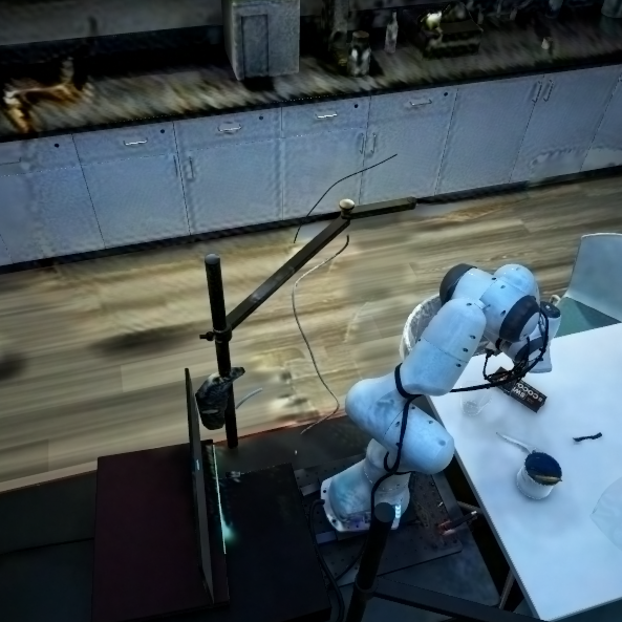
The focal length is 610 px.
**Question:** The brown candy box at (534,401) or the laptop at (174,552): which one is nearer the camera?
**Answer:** the laptop

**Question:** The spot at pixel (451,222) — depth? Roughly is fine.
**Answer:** roughly 3.5 metres

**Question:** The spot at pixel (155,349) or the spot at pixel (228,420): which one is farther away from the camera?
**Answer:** the spot at pixel (155,349)

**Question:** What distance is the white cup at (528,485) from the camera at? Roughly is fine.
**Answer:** roughly 1.6 metres

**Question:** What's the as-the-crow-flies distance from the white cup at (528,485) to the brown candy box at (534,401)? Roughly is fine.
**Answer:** roughly 0.3 metres

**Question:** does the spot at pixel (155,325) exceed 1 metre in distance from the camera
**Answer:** yes

